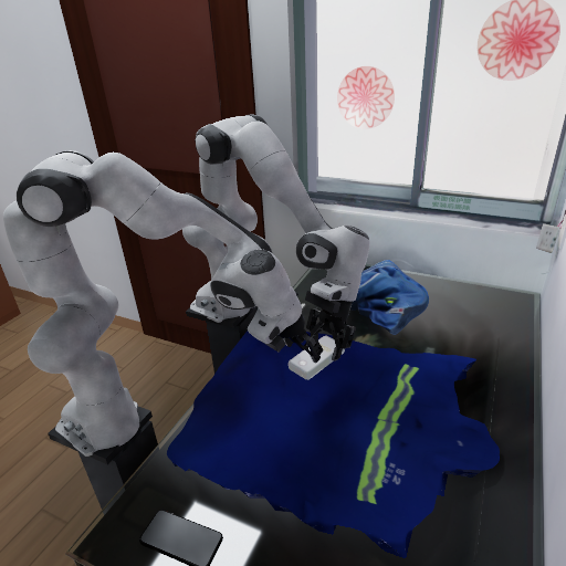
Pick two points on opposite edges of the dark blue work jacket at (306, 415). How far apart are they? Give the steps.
Real size ≈ 74.8 cm
Edge pixels: (205, 384), (480, 471)
Size in pixels = √((480 - 205)² + (471 - 384)²) = 288 px
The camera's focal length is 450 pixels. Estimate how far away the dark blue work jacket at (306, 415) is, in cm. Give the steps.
Depth = focal length · real size / size in pixels = 450 · 74.8 / 288 = 116.9 cm
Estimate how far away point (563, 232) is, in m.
1.403
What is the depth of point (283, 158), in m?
1.141
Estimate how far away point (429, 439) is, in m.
1.121
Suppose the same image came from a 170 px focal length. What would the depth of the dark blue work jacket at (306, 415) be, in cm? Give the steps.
Depth = focal length · real size / size in pixels = 170 · 74.8 / 288 = 44.2 cm
